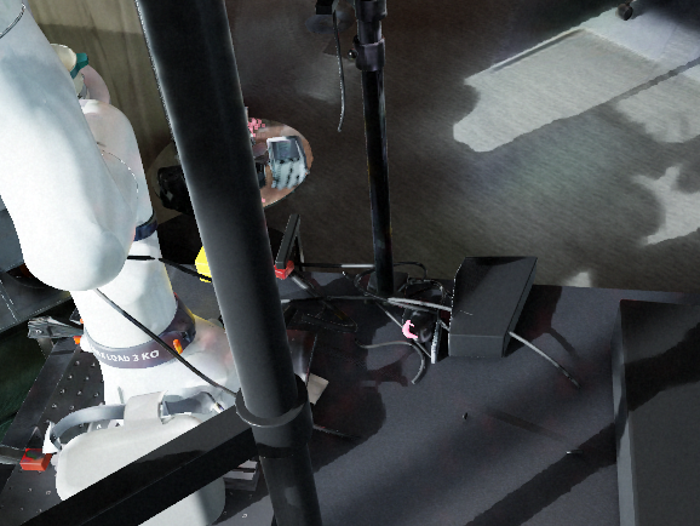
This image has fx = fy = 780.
From the camera's point of view, how much farther is the spot at (371, 451) than the spot at (240, 379)?
49.1 cm.

From the camera's point of view, how much farther is the dark grey box located at (486, 333) than the spot at (154, 359)?
14.2 cm.

From the camera's point of view, how much farther is the spot at (314, 327) than the spot at (68, 147)?
44.3 cm.

